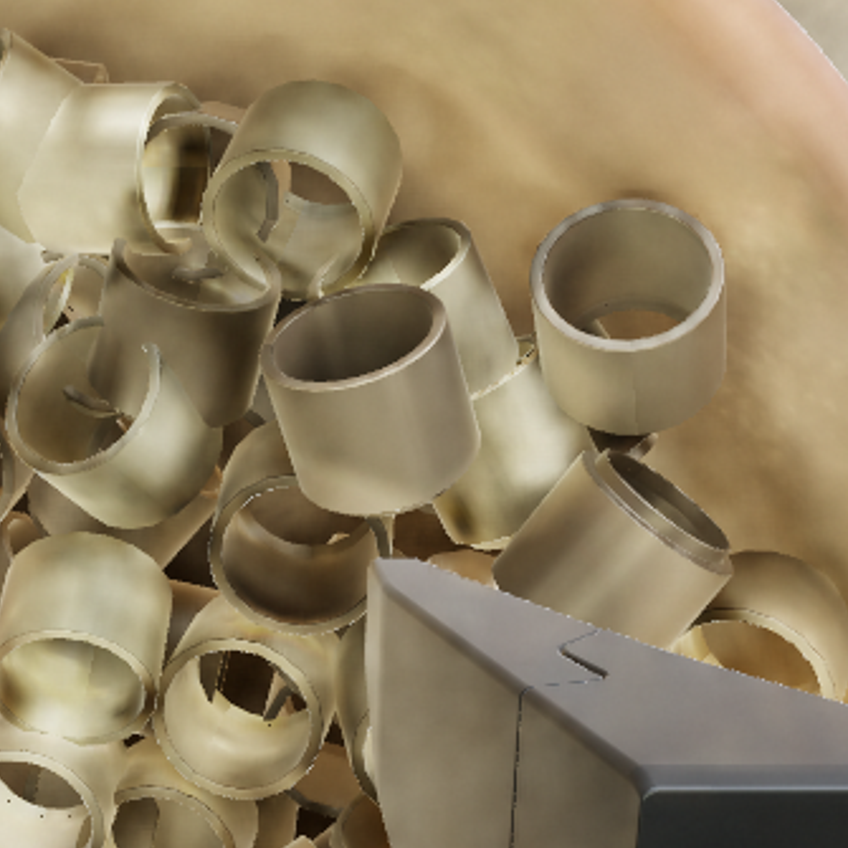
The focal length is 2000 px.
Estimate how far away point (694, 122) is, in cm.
26.0
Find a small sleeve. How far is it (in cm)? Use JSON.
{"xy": [342, 411], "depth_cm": 26.0}
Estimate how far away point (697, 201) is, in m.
0.27
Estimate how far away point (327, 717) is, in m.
0.30
